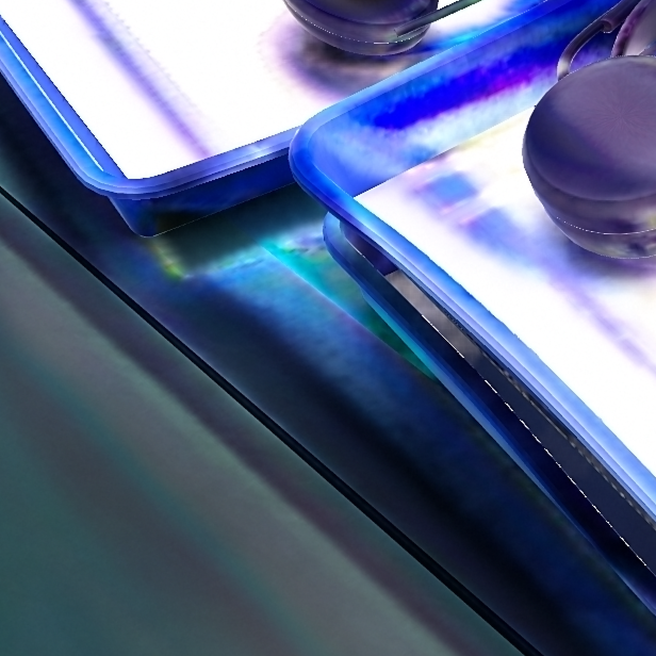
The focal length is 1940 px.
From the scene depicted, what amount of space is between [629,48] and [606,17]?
0.046ft

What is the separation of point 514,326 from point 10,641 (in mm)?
191

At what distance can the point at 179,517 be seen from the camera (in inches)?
25.39

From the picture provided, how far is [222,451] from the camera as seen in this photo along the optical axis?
0.664 m

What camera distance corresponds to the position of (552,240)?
660 millimetres

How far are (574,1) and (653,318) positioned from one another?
0.440 feet

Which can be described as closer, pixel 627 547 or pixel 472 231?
pixel 627 547

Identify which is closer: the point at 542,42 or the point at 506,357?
the point at 506,357

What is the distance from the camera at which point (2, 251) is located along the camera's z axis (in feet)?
2.446

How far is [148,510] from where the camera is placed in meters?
0.648

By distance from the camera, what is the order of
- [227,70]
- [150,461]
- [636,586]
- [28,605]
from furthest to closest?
[227,70] > [150,461] > [28,605] > [636,586]

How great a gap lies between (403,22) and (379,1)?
1.3cm

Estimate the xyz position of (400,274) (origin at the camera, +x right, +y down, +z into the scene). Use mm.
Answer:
(27, -20, 713)

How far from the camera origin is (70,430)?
67.6 cm

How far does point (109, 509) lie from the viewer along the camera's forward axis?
65.0cm

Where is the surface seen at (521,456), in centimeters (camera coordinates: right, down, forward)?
(6.0, 4.0, 60.3)

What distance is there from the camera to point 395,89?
674 millimetres

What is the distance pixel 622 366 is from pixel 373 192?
11.8 cm

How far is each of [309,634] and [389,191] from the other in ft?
0.541

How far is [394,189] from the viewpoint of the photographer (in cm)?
68.3

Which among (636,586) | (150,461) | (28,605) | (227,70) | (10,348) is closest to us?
(636,586)

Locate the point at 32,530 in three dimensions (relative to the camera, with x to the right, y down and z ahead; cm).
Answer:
(-9.9, 6.8, 64.5)

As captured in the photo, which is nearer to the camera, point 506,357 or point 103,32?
point 506,357
